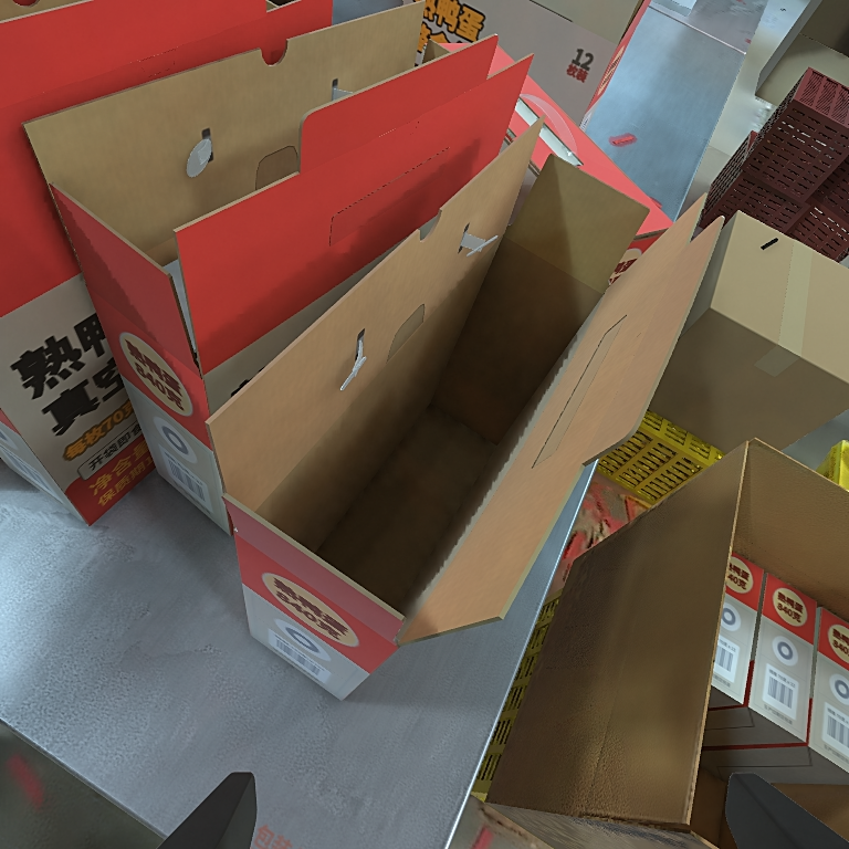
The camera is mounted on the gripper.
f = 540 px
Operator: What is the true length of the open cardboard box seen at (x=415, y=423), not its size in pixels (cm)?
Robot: about 34.7 centimeters
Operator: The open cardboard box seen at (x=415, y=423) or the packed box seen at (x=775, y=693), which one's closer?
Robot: the open cardboard box
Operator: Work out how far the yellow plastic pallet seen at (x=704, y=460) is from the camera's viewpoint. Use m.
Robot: about 1.357 meters
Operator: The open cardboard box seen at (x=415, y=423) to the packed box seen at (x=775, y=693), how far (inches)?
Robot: about 25.6 inches
